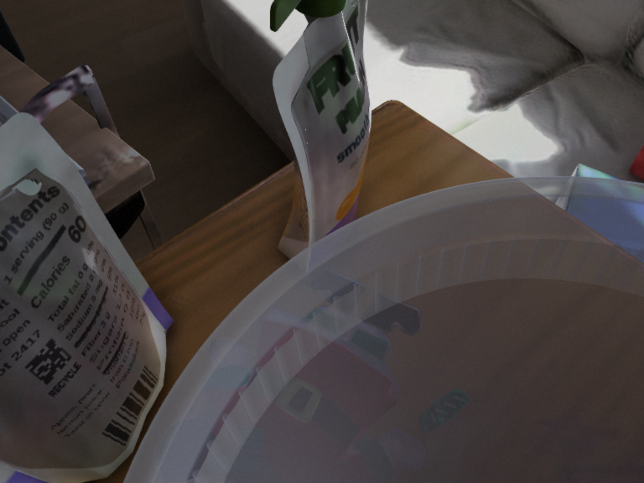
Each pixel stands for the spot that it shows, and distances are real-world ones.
Prompt: how far between the point at <135, 200> and the point at <335, 7>
Response: Approx. 54.5 cm

Prompt: Which is closer to where the photo was taken from, the point at <145, 135> or the point at <64, 350>?
Response: The point at <64, 350>

Prompt: How far does the camera sit from the point at <135, 200>?
Response: Approx. 67.0 cm

Prompt: How far off is the point at <119, 390> from whoever took this picture?
Response: Approx. 19.0 cm

Prompt: Depth reading at the point at <335, 7>?
Response: Approx. 17.1 cm

Prompt: Between the point at <282, 99> and the point at <183, 64>, how much farther out is the latter?
Response: Approx. 167.6 cm

Prompt: What's the spatial distance between the point at <282, 99> and the point at <119, 390>?
Response: Approx. 10.7 cm

Prompt: how far between the point at <64, 350> and the point at <145, 135>
Response: Approx. 158.4 cm

